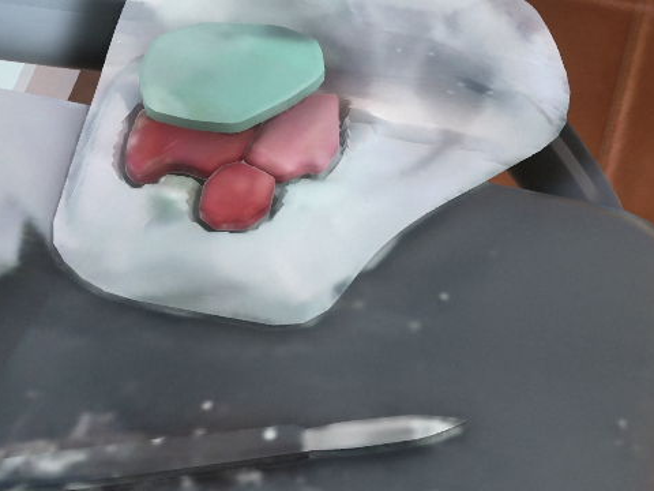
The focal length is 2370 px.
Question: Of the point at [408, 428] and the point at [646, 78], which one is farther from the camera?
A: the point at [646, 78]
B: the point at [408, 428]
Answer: A: the point at [646, 78]

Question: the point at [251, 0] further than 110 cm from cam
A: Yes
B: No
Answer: B: No

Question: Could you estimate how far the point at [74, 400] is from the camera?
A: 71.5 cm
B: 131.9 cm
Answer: A: 71.5 cm

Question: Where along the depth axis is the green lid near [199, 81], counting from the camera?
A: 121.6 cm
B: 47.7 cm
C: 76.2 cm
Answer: C: 76.2 cm

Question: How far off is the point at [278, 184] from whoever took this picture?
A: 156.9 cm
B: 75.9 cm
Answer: B: 75.9 cm

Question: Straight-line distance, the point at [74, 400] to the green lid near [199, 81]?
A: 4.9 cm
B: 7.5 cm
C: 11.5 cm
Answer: C: 11.5 cm

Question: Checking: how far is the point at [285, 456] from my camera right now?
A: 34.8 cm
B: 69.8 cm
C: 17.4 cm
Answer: B: 69.8 cm

